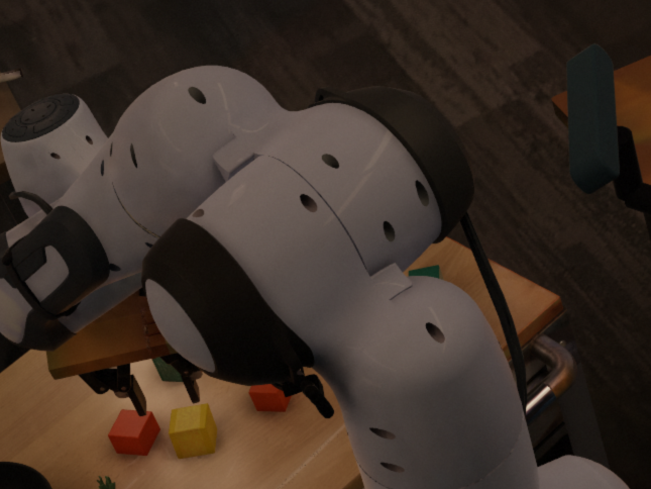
### Tell me how far into the scene the red block at (127, 442) sits, measured from the camera.
5.9ft.

### Tell me how far into the scene the spot at pixel (268, 140) sits, measured from the camera.
3.6ft.

### Tell me how far into the scene the yellow block at (199, 424) sits, measured from the camera.
5.8ft.

### Tell me how far into the scene the spot at pixel (207, 130) sits, measured from the camera.
3.7ft.

### Tell me how far into the scene the spot at pixel (93, 219) sits, measured from the camera.
4.1ft.

### Tell me how far into the scene the spot at pixel (65, 476) sits, measured from the camera.
6.0ft.

### The spot at pixel (80, 113) and the spot at pixel (68, 217): which is further from the camera?
The spot at pixel (80, 113).

